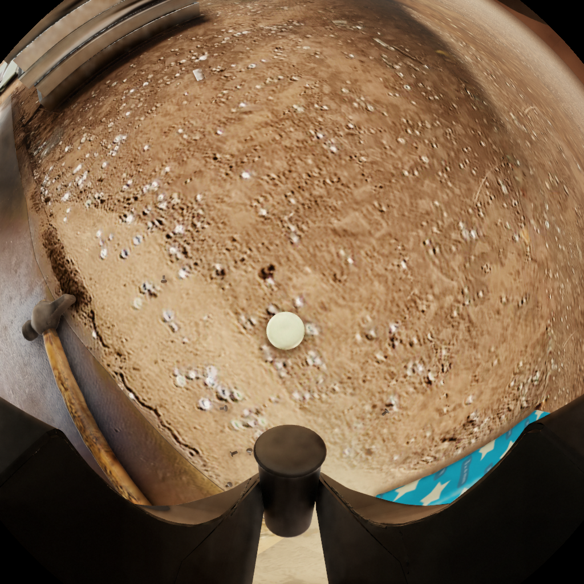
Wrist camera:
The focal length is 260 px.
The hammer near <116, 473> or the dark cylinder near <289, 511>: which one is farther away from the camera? the hammer
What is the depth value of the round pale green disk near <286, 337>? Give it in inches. 9.1 inches
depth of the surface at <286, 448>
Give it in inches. 3.0 inches
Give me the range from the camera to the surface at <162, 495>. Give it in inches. 7.6 inches
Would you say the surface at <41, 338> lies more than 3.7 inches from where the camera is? yes
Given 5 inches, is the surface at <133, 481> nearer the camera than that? no
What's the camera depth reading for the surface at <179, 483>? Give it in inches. 7.8 inches
